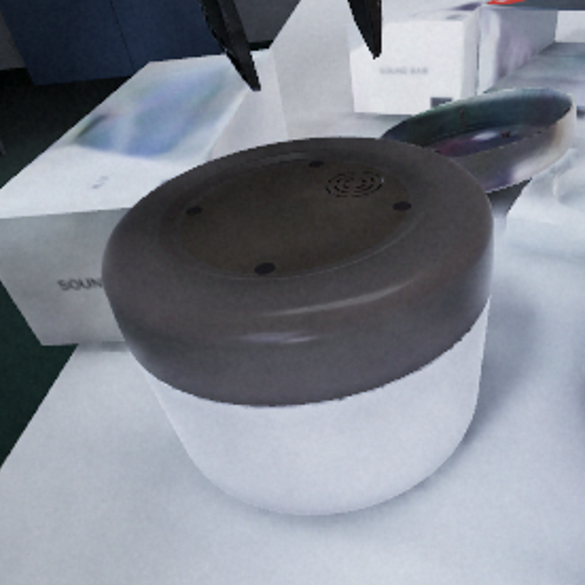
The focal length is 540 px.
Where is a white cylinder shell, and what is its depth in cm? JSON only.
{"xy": [427, 422], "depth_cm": 22.8}
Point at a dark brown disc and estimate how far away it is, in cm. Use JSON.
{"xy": [274, 276], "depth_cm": 19.9}
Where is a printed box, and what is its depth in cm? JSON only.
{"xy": [528, 13], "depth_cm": 71.3}
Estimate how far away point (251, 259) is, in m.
0.210
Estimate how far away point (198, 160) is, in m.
0.348
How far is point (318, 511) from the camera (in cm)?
24.6
